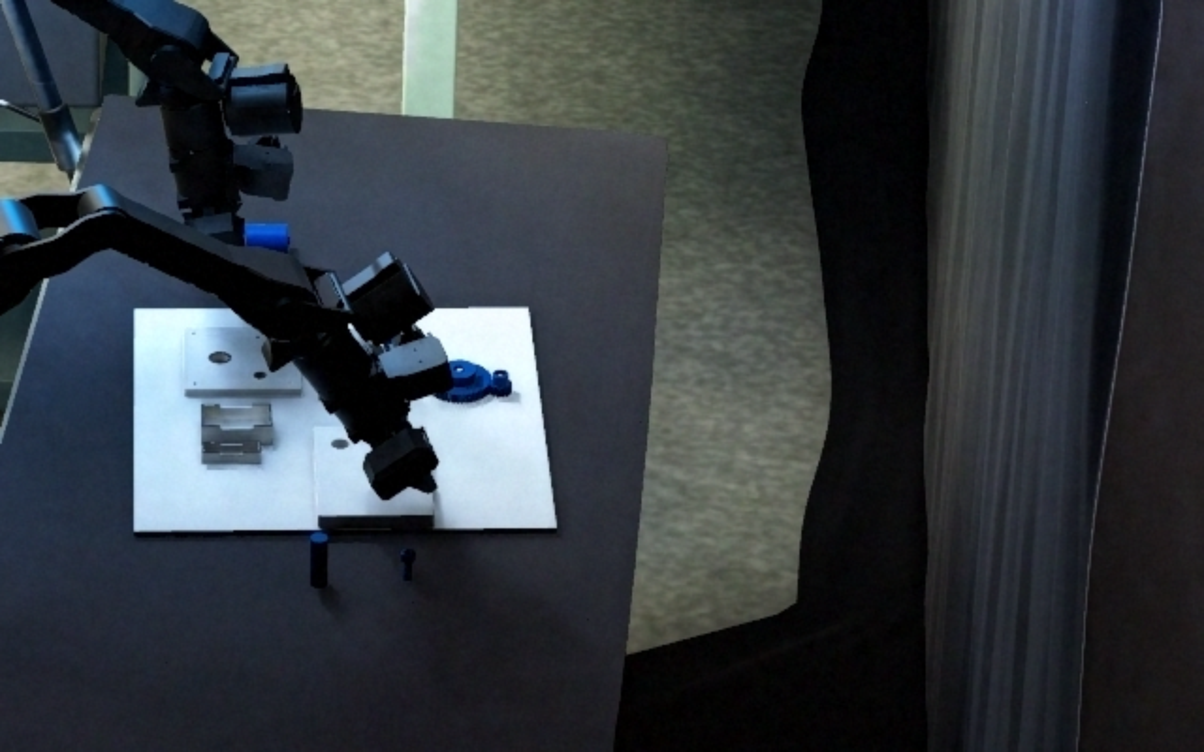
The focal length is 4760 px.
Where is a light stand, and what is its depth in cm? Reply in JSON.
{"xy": [72, 147], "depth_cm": 496.6}
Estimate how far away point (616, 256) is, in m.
4.76
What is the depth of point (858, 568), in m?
5.82
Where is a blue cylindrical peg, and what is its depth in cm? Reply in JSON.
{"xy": [318, 563], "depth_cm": 423.5}
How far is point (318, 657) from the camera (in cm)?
416.1
